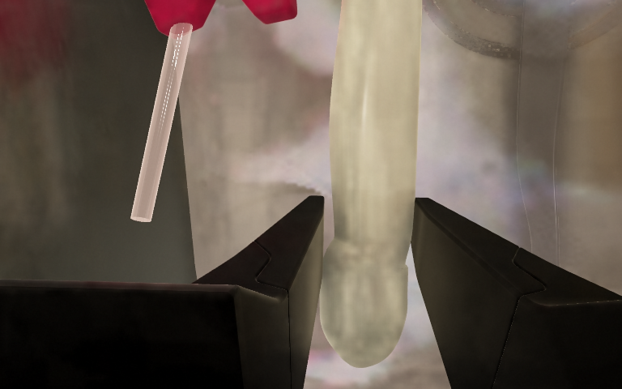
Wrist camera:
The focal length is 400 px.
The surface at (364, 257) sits 95 millimeters from the camera.
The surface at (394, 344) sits 108 millimeters from the camera.
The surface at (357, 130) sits 89 millimeters from the camera.
